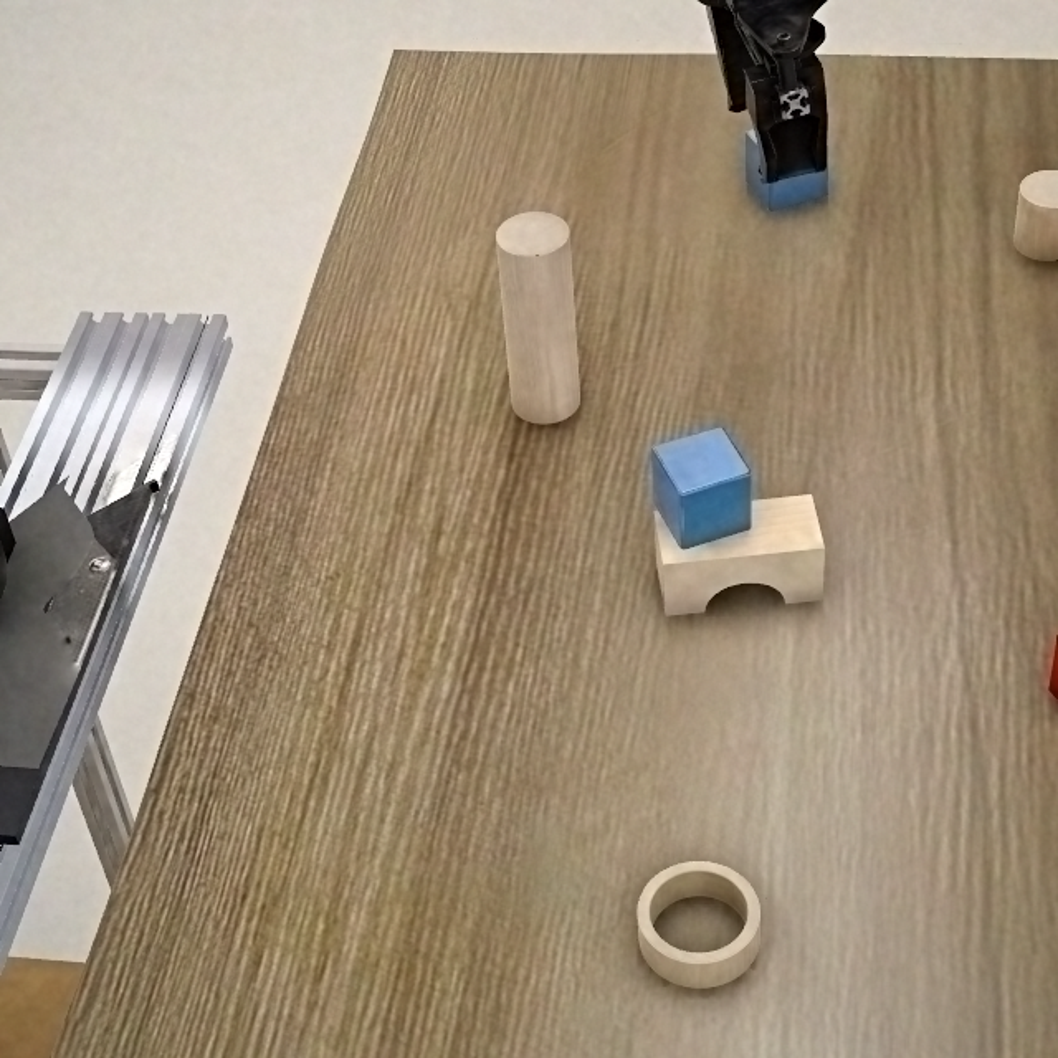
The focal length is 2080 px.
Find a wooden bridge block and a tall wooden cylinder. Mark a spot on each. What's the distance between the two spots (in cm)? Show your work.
Wooden bridge block: at (789, 554), depth: about 78.5 cm
Tall wooden cylinder: at (543, 300), depth: about 84.1 cm
Offset in the image plane: about 13.8 cm
Depth offset = 84.1 - 78.5 = 5.6 cm
Straight-line distance = sqrt(offset in the image plane^2 + depth offset^2) = sqrt(13.8^2 + 5.6^2) = 14.9 cm
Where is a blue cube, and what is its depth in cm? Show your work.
Position in the image: (705, 467)
Opposite edges: (687, 436), (717, 538)
Size in the image = sqrt((717 - 687)^2 + (538 - 436)^2) = 106 px
Actual size: about 4.0 cm
Distance from the camera = focal length * actual size / size in the image = 2080 * 4.0 / 106 = 78.5 cm
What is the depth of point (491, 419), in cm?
89.5
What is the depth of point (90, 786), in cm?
120.5
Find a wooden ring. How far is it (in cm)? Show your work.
Position in the image: (726, 886)
Opposite edges: (698, 861), (698, 988)
Size in the image = 988 - 861 = 127 px
Actual size: about 4.3 cm
Distance from the camera = focal length * actual size / size in the image = 2080 * 4.3 / 127 = 70.4 cm
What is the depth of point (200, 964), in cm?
70.8
